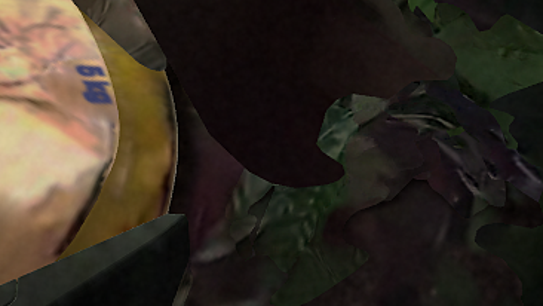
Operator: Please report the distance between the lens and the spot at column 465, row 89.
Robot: It's roughly 12.4 inches from the lens.
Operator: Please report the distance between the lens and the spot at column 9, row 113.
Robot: It's roughly 14.3 inches from the lens.
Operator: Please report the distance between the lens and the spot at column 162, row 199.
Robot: It's roughly 17.0 inches from the lens.
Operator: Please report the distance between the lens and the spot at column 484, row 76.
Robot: It's roughly 12.4 inches from the lens.
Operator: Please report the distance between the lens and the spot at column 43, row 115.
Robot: It's roughly 14.7 inches from the lens.
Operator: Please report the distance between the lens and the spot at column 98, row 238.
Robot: It's roughly 15.7 inches from the lens.
